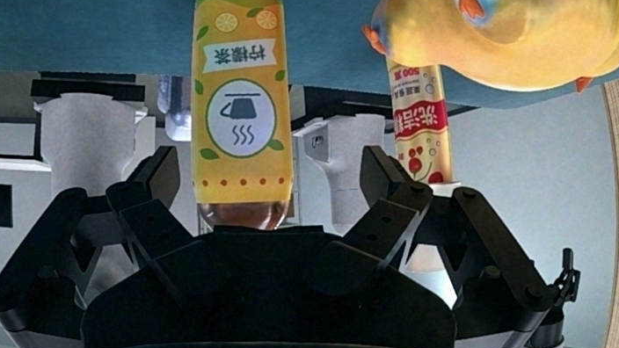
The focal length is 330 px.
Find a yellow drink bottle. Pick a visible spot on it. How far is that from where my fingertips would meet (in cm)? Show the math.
Where the fingertips would meet: pixel (269, 159), depth: about 15.5 cm
Yellow drink bottle: pixel (255, 97), depth: about 18.6 cm
Forward = object depth - fingertip depth = 18.6 - 15.5 = 3.1 cm
Right of the fingertips: about -0.8 cm
Down from the fingertips: about -3.2 cm
Distance = sqrt(forward^2 + right^2 + down^2) = sqrt(3.1^2 + (-0.8)^2 + (-3.2)^2) = 4.5 cm
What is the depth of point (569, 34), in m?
0.09
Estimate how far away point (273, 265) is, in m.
0.07
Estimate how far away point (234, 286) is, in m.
0.07
